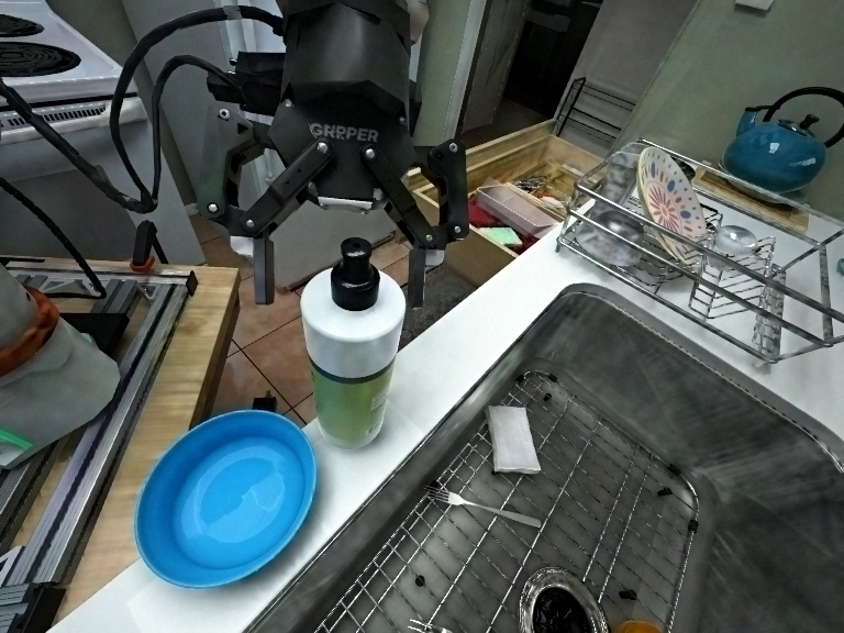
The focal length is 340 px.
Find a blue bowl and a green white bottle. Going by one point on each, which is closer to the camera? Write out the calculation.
Blue bowl: at (221, 536), depth ≈ 25.5 cm
Green white bottle: at (344, 356), depth ≈ 19.3 cm
Depths: 19.3 < 25.5
Closer to the camera: green white bottle
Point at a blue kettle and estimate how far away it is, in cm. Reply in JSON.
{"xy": [796, 159], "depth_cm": 78.8}
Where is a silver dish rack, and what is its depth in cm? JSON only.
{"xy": [768, 279], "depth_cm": 40.4}
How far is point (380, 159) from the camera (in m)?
0.189
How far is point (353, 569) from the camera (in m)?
0.438
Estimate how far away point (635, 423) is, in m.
0.621
